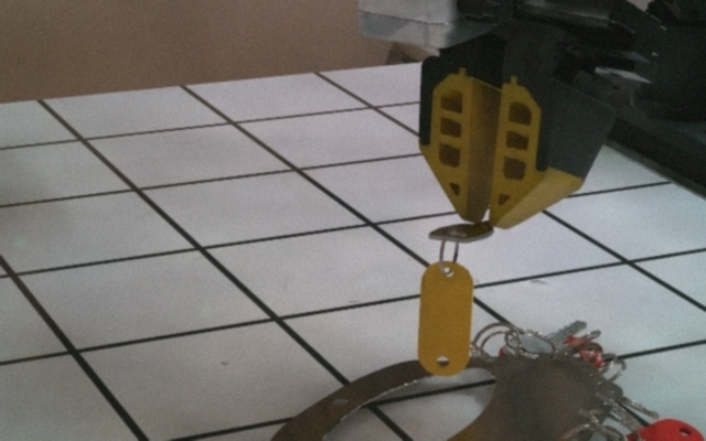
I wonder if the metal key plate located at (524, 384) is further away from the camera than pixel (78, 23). nope
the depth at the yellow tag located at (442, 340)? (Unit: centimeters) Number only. 75.0
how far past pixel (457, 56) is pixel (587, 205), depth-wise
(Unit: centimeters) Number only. 27.9
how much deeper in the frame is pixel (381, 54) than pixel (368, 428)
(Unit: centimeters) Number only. 63.5
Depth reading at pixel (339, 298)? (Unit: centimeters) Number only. 88.4
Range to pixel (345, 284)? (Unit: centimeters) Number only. 90.0
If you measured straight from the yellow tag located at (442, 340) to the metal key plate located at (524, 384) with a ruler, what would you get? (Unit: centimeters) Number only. 4.3
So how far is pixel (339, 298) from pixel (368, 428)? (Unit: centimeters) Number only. 14.1
